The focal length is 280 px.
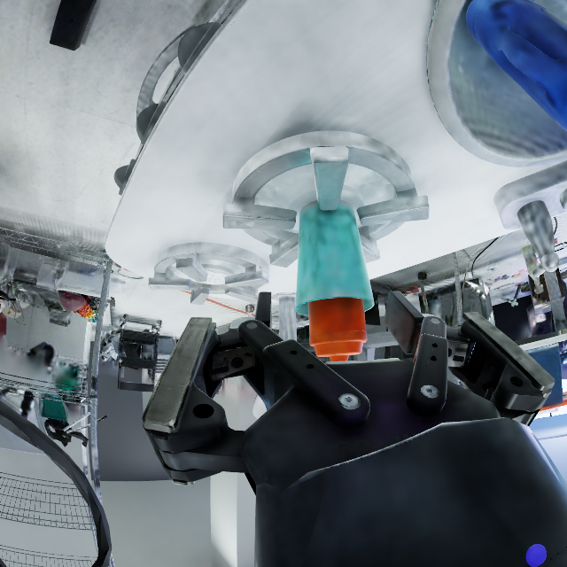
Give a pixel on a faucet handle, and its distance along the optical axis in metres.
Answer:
[541, 239], 0.149 metres

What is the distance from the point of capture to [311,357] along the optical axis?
9.0 cm

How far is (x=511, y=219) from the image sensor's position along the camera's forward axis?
0.590 ft

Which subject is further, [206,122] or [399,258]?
[399,258]

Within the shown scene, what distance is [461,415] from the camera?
6.8cm

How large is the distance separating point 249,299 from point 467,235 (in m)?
0.26

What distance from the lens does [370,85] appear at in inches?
4.18

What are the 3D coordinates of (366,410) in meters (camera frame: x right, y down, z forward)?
(0.022, 0.034, 0.068)

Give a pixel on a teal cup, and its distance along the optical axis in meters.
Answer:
(339, 239), 0.163 meters

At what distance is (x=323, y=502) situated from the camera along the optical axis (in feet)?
0.12

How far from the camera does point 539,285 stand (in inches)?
44.20

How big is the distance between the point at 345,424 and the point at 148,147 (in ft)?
0.55

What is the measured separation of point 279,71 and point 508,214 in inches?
7.92

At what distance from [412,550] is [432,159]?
0.19 meters

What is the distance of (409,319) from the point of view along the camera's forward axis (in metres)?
0.13

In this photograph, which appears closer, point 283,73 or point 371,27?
point 371,27

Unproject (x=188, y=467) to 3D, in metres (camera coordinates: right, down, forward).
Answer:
(-0.028, 0.055, 0.069)

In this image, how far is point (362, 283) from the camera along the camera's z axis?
15.6 centimetres

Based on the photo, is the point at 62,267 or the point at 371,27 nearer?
the point at 371,27
